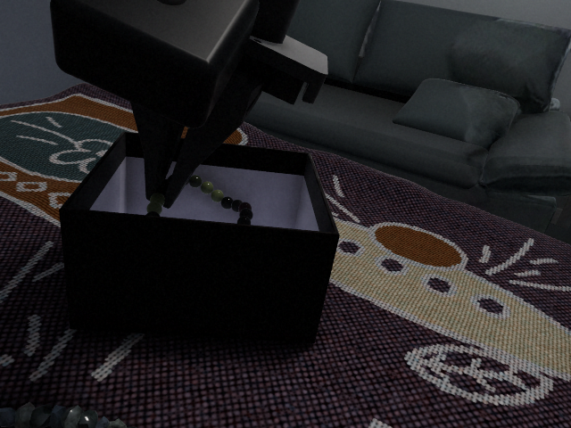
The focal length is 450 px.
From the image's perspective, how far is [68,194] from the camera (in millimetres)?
307

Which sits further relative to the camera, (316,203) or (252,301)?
(316,203)

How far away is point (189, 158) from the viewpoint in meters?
0.210

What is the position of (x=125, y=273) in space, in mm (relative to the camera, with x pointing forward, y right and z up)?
(192, -68, -25)

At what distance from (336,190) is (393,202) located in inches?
1.92

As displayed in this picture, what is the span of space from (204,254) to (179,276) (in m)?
0.016

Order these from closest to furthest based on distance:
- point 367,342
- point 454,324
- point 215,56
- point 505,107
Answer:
1. point 215,56
2. point 367,342
3. point 454,324
4. point 505,107

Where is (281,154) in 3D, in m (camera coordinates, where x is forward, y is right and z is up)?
(0.278, -0.002, 0.037)

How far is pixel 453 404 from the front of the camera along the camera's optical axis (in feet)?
0.649

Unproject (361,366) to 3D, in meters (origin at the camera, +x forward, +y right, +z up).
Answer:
(0.211, 0.036, -0.071)

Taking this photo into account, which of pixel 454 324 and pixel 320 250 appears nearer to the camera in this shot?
pixel 320 250

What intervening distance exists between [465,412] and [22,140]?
39.2 centimetres

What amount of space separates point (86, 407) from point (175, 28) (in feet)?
0.469

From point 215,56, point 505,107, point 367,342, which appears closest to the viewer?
point 215,56

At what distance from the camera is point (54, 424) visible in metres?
0.158

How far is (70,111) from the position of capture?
47.7 cm

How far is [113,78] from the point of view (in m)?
0.114

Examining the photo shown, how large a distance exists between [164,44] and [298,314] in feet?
0.457

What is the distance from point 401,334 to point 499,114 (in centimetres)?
177.4

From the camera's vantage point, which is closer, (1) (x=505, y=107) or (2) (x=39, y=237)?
(2) (x=39, y=237)

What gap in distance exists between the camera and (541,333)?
0.253 m

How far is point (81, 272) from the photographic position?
19.0 centimetres

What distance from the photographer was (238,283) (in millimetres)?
199
